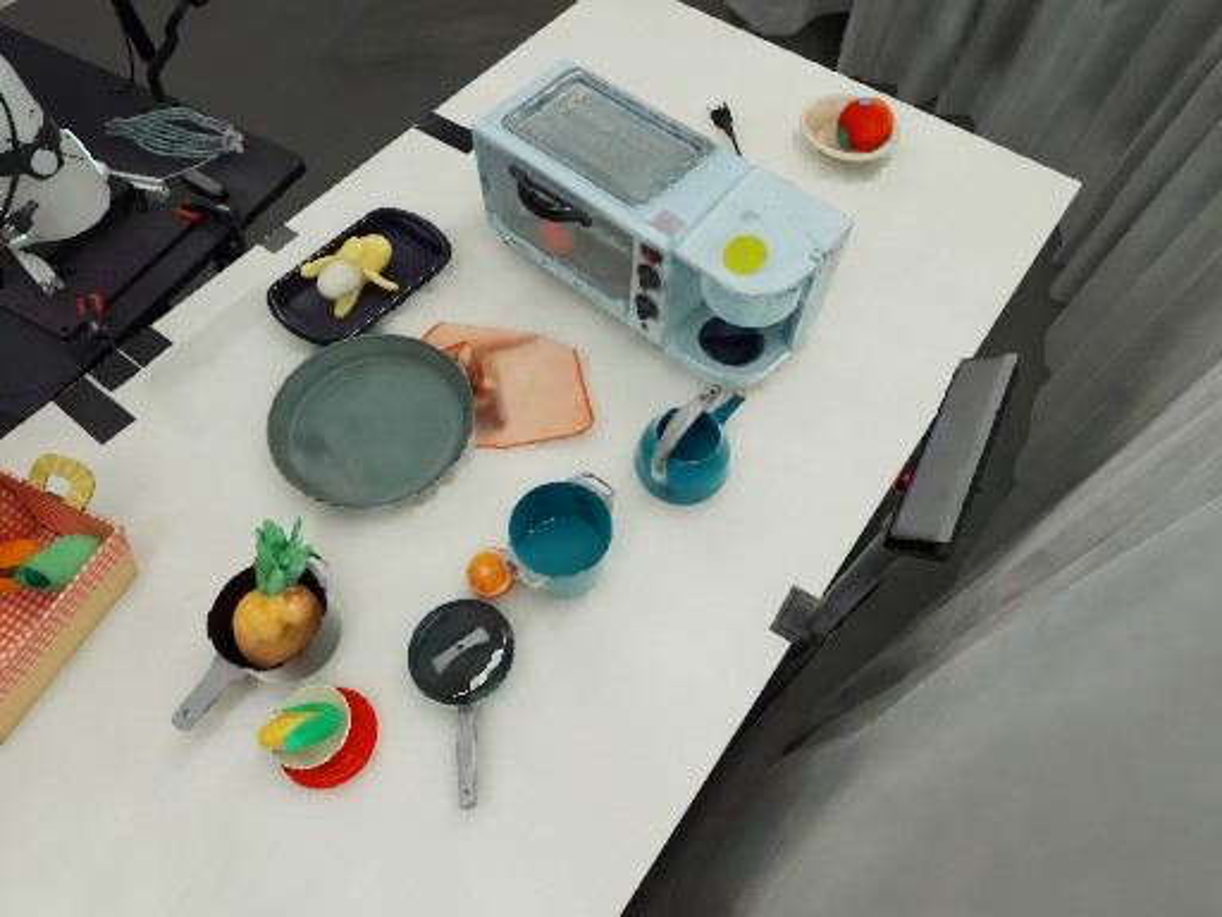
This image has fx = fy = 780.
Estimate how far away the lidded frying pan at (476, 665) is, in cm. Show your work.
Actual size ≈ 11.1 cm
Edges: (408, 653), (514, 653)
Size in pixels = 514 - 408 = 106 px
Depth = focal length × actual size / size in pixels = 780 × 11.1 / 106 = 81.7 cm
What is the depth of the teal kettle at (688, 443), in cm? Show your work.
Actual size ≈ 10.9 cm
Edges: (640, 433), (730, 452)
Size in pixels = √((730 - 640)² + (452 - 433)²) = 92 px
Depth = focal length × actual size / size in pixels = 780 × 10.9 / 92 = 92.4 cm
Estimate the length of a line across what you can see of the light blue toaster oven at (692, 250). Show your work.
Actual size ≈ 49.1 cm
Edges: (472, 130), (818, 319)
Size in pixels = √((818 - 472)² + (319 - 130)²) = 394 px
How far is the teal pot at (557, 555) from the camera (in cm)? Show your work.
Actual size ≈ 13.0 cm
Edges: (549, 596), (568, 480)
Size in pixels = √((568 - 549)² + (596 - 480)²) = 118 px
Depth = focal length × actual size / size in pixels = 780 × 13.0 / 118 = 85.9 cm
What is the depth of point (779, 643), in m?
0.873
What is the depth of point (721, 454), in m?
0.918
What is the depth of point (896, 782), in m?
0.501
